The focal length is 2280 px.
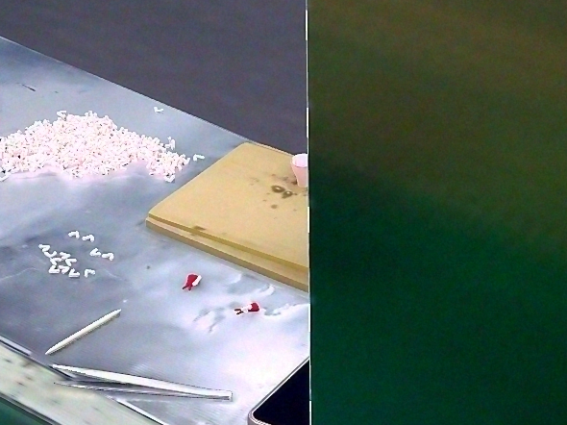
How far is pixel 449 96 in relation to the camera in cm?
107.5

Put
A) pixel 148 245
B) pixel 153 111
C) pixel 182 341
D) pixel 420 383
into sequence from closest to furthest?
pixel 420 383 < pixel 182 341 < pixel 148 245 < pixel 153 111

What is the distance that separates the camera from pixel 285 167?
1.60 metres

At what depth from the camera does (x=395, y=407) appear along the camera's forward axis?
118.8 centimetres

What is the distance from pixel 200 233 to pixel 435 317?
16.39 inches

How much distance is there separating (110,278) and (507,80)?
1.683ft

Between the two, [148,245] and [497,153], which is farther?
[148,245]

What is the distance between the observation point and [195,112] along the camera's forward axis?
3.40m

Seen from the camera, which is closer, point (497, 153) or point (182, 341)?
point (497, 153)

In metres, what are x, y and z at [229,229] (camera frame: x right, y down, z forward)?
(-0.037, 0.011, 1.535)

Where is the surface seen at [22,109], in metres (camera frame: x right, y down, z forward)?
(-0.196, -0.077, 1.709)

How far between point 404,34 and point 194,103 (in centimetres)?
235.8

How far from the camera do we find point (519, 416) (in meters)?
1.13

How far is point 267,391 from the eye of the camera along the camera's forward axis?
1.39 meters

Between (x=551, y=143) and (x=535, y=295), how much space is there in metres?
0.08

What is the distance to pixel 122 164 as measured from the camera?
163.1 centimetres

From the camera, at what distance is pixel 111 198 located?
5.225 feet
